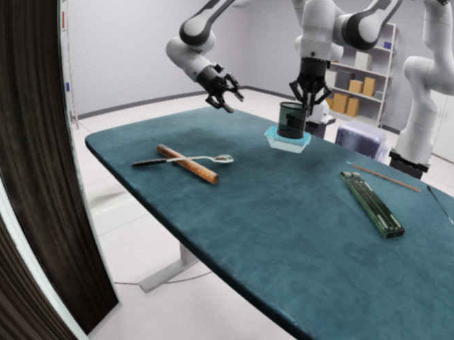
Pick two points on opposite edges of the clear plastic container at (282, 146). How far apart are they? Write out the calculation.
Actual span ≈ 10.9 cm
Edge pixels: (269, 142), (302, 149)
Span in the image = sqrt((302 - 269)^2 + (149 - 142)^2) = 34 px
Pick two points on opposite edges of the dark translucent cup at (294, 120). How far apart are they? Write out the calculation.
Actual span ≈ 8.0 cm
Edge pixels: (278, 118), (305, 122)
Span in the image = sqrt((305 - 278)^2 + (122 - 118)^2) = 27 px
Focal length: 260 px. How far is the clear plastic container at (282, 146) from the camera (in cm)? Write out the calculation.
Depth = focal length * actual span / span in the image = 260 * 10.9 / 34 = 83.4 cm
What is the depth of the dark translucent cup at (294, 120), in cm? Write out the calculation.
Depth = focal length * actual span / span in the image = 260 * 8.0 / 27 = 77.0 cm
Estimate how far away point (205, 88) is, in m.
0.86
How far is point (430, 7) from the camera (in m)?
0.52
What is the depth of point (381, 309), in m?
0.31
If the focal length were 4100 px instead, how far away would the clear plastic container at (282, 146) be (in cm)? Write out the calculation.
Depth = focal length * actual span / span in the image = 4100 * 10.9 / 34 = 1314.4 cm
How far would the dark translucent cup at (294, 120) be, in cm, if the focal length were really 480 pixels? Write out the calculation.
Depth = focal length * actual span / span in the image = 480 * 8.0 / 27 = 142.2 cm
